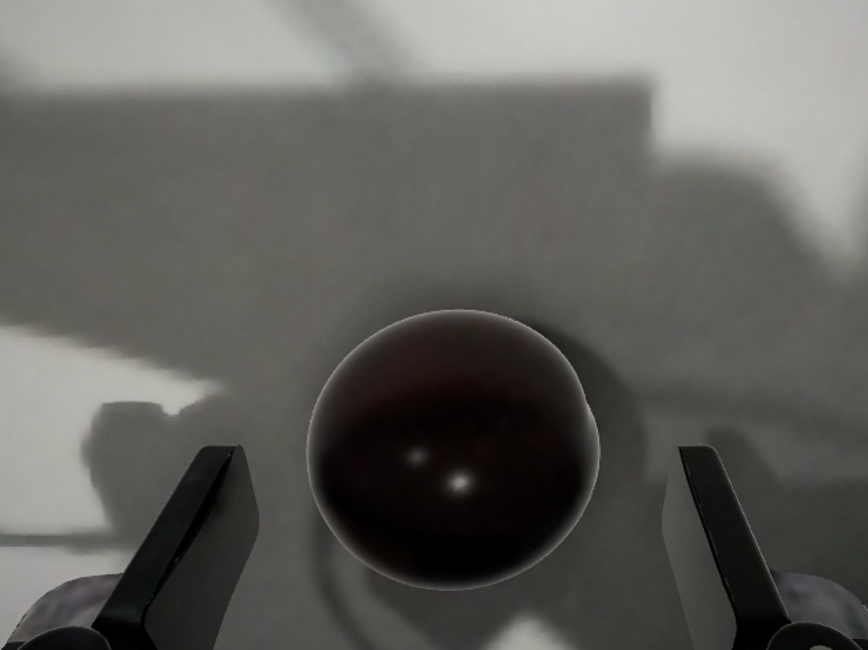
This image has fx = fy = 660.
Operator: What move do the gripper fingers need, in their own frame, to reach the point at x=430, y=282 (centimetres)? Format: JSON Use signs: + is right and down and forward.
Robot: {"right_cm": -0.7, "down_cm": -2.3, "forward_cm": 2.5}
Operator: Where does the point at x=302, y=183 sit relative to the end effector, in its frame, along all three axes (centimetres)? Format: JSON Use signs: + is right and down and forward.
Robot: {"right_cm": -3.0, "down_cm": -4.4, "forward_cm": 2.5}
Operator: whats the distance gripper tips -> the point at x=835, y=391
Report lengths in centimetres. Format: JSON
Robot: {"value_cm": 8.9}
